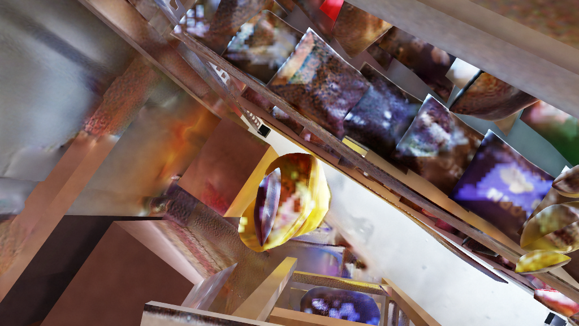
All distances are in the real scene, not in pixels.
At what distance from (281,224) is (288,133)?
24.7cm

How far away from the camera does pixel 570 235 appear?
0.323 metres

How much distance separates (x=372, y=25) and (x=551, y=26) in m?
0.297

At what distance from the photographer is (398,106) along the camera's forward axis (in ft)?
1.439

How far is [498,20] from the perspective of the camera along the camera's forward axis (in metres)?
0.154

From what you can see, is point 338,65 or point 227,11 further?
point 227,11

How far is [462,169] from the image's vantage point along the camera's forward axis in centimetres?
41.8

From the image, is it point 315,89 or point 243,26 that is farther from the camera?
point 243,26

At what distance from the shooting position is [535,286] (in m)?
0.687

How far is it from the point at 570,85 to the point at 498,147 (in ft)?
0.868

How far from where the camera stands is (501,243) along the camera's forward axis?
37.5 cm

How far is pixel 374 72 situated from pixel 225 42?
24.3 cm

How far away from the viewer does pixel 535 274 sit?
1.329 feet

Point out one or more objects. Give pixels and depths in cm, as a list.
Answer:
- yellow plastic bag (304, 184): 78.9 cm
- snack packet (336, 88): 42.9 cm

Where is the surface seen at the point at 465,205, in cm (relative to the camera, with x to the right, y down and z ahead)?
(23.5, 5.6, 40.5)

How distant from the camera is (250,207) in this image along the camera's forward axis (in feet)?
2.965

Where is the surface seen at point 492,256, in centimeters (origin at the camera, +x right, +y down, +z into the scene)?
(47.6, 21.8, 70.8)

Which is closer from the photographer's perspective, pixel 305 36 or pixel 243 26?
pixel 305 36
